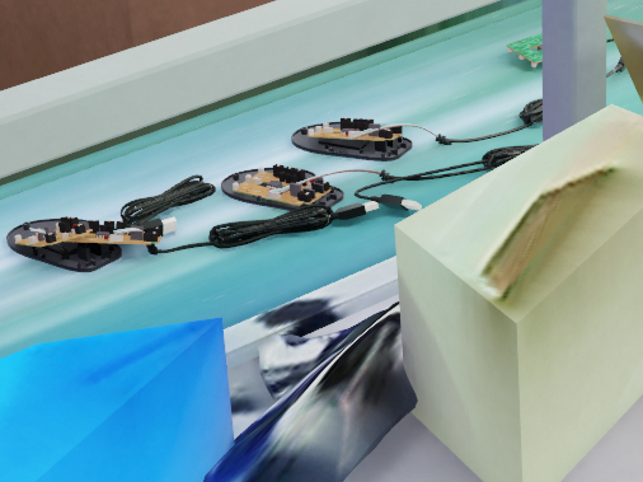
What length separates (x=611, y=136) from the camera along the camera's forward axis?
1371mm

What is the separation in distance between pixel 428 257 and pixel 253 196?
0.442 meters

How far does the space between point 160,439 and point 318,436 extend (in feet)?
0.359

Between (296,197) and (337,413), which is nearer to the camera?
(337,413)

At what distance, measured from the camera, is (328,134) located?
1.738 meters

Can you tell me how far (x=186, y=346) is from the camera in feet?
3.951

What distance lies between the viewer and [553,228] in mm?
1249

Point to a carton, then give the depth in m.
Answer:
[494, 324], 1.167 m

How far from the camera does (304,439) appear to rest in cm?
124.5

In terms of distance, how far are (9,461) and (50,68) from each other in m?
1.631

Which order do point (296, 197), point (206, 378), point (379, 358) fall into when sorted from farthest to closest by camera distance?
point (296, 197)
point (379, 358)
point (206, 378)

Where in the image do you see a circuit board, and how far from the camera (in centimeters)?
[296,193], 163.6 centimeters

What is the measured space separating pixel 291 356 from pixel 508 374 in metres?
0.265

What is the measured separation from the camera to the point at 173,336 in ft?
3.996

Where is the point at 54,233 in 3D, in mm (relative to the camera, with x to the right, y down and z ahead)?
(-213, -6, 1575)

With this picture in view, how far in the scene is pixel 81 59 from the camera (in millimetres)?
2602

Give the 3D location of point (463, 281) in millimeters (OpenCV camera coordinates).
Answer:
(85, 24, 1194)

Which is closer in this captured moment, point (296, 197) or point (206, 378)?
point (206, 378)

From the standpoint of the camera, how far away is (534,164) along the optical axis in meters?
1.338
